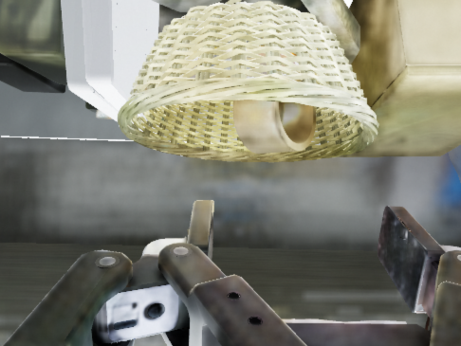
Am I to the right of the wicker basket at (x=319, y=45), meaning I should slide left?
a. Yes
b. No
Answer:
b.
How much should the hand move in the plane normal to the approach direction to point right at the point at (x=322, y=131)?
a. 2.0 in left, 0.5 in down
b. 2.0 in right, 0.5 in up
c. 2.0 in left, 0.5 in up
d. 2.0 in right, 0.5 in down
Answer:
d.
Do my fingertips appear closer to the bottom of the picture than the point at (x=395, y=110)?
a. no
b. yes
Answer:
b.
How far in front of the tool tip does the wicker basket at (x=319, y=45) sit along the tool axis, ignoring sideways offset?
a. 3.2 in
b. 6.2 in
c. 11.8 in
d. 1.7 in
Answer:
a.
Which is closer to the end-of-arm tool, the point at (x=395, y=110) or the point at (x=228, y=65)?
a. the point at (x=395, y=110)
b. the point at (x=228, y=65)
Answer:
b.
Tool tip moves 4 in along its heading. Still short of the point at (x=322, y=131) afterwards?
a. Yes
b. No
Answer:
a.
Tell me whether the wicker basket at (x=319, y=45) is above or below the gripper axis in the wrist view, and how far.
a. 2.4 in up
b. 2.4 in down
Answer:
a.
